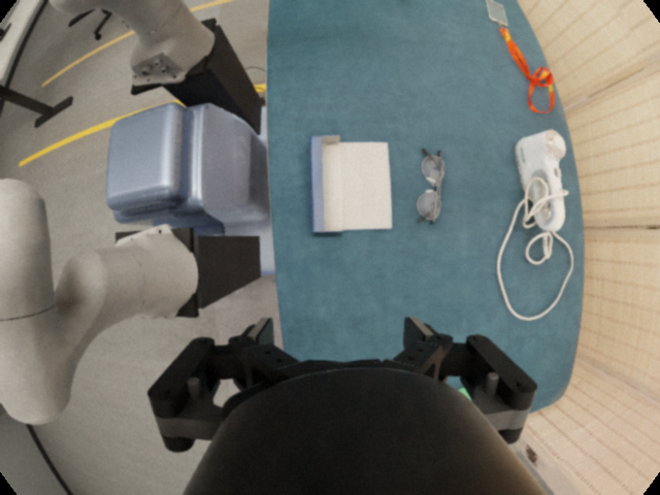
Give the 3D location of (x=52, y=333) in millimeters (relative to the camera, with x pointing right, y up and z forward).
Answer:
(-270, -84, 159)

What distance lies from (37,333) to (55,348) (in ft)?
0.09

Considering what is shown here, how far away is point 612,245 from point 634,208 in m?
0.14

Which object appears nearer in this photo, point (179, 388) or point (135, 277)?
point (179, 388)

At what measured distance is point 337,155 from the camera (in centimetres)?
46.1

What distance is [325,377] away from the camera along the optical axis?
0.160 feet

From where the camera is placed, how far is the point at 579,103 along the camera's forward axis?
616 millimetres

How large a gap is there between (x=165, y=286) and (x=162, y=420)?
0.38 meters

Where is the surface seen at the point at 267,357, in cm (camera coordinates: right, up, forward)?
(-2.4, -4.2, 9.8)

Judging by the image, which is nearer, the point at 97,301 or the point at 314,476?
the point at 314,476

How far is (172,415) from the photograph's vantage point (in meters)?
0.07

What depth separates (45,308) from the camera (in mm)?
157

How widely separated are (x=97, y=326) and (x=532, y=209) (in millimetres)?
659

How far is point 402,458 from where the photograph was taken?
0.085 feet

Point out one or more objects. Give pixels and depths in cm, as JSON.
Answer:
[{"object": "orange lanyard", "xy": [505, 34], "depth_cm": 43.3}, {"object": "badge holder", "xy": [496, 12], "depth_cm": 43.4}, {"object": "white garment steamer", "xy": [530, 151], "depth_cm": 40.5}, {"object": "glasses", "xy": [430, 168], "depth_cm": 45.9}, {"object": "open box", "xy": [360, 203], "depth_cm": 46.3}]

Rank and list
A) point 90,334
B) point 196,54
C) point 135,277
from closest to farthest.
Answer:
point 90,334
point 135,277
point 196,54

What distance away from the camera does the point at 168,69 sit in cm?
43.4

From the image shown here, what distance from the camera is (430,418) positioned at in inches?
1.37
